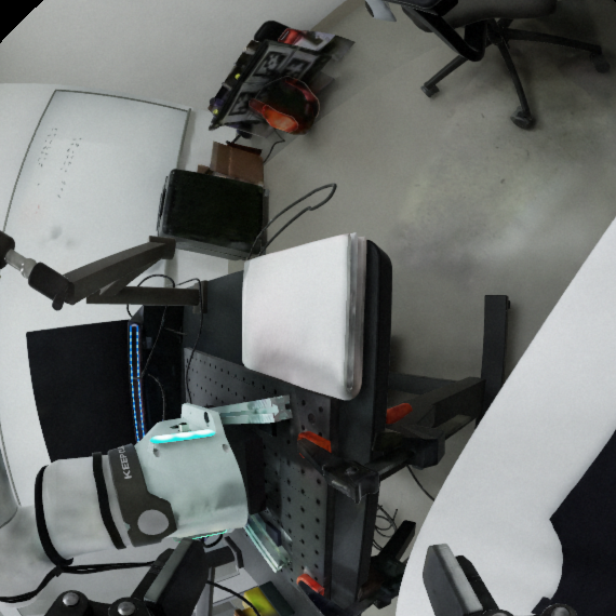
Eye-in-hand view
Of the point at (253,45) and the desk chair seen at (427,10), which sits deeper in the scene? point at (253,45)
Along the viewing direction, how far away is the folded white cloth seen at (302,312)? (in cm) 26.2
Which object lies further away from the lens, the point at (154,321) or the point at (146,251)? point at (154,321)
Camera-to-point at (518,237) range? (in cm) 73.9
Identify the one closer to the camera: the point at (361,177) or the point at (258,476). point at (258,476)
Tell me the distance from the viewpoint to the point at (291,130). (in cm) 139.3
